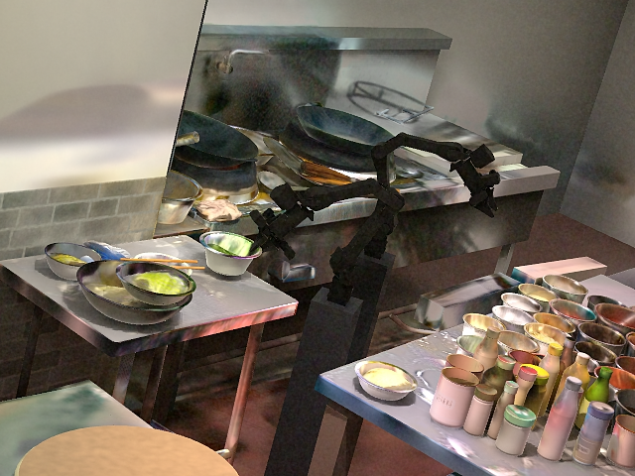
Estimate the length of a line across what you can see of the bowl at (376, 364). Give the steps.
Real span ≈ 16.4 cm
Edges: (355, 372), (414, 389)
Apparent span = √((414 − 355)² + (389 − 372)²) = 61 px
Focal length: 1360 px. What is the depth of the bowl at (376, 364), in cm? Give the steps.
Distance from the camera = focal length × real span / apparent span = 1360 × 16.4 / 61 = 365.6 cm
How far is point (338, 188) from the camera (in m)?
4.141
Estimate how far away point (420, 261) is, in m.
5.813
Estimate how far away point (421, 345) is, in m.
4.066
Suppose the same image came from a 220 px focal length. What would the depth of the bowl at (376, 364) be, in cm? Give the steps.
Distance from the camera = focal length × real span / apparent span = 220 × 16.4 / 61 = 59.1 cm
